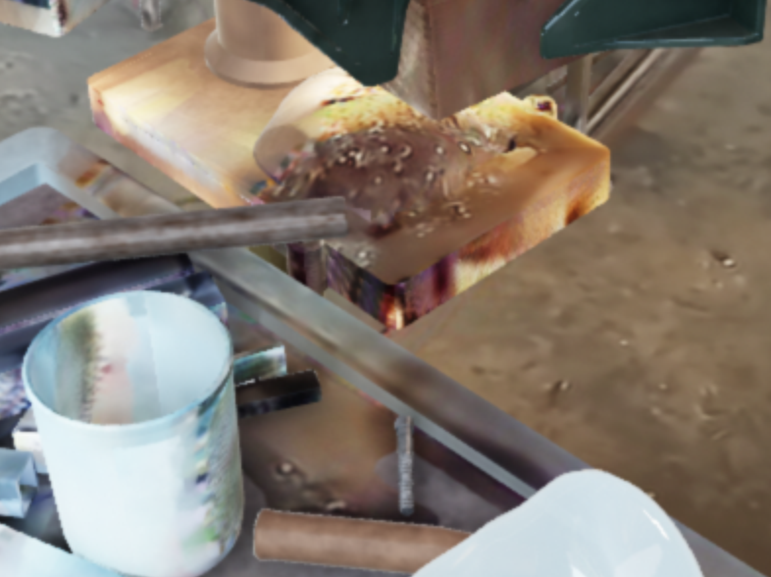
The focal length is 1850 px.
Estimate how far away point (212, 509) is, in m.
0.646
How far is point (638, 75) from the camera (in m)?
2.540
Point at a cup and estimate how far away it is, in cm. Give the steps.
Position in the image: (138, 497)
Endpoints: (47, 463), (236, 416)
Span in the image = √((236 - 47)² + (463 - 416)²) = 195 px
Physical span ≈ 6.7 cm
Distance = focal length × physical span / span in the image = 1850 × 6.7 / 195 = 63.6 cm
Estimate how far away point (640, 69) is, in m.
2.540
